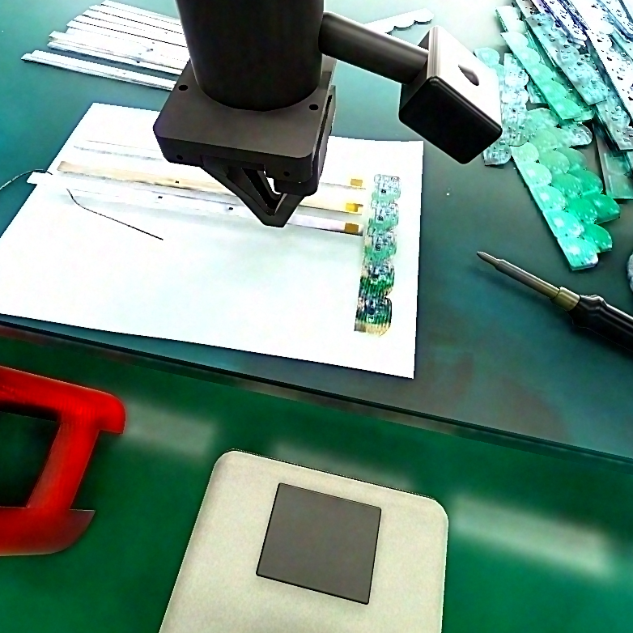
Query: Please tell me the depth of pixel [611, 426] as seen from the camera.
Result: about 21.6 centimetres
Query: What's the camera's distance to the white sheet at [218, 306]?
Result: about 24.1 centimetres
Query: At what distance from the camera does the white strip at [117, 191] appear?
Result: about 25.9 centimetres
Query: Can you measure the white strip at [117, 191] to the white sheet at [218, 306]?
Result: about 11.1 centimetres
Query: Tell me the distance between the camera and the green circuit board at [383, 219].
Result: about 27.2 centimetres
Query: Can you tell if pixel [377, 19] is closer to the camera than pixel [385, 104]? (Y/N)
Result: N
Query: depth of pixel [238, 422]
Result: about 94.1 centimetres
Query: Is pixel [599, 392] more in the foreground than pixel [6, 498]? (Y/N)
Result: Y
